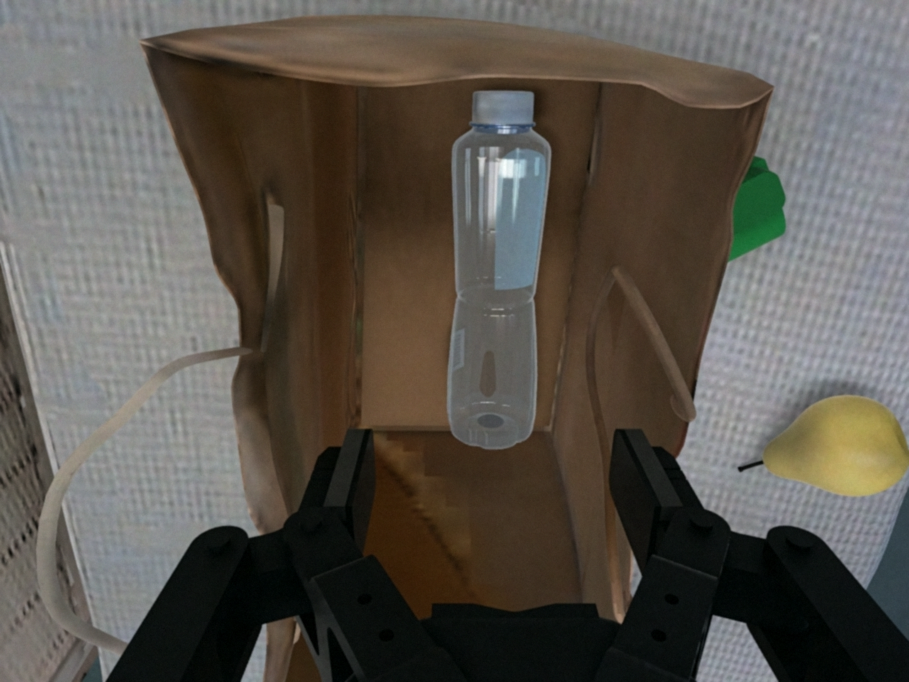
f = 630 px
Gripper vs the clear water bottle at pixel (501,229) in the camera picture: move up or move down to point straight at it?
Up.

Along the gripper's pointing direction, how far is the fingertip plane from the spot at (645,136)?
0.170m.

Which one's nearer to the gripper jaws — the yellow fruit at pixel (873,462) or the spot at (421,531)?
The spot at (421,531).

How far should the hand move laterally to line up with the clear water bottle at pixel (501,229)?
Right 0.017m.

fingertips to the clear water bottle at pixel (501,229), forward component along the tool axis only?
0.216m.

I need to point straight at the spot at (645,136). How much left/right, how much up/down?
Right 0.083m, up 0.073m.

How far away from the fingertips is the spot at (809,448)?
0.374m.

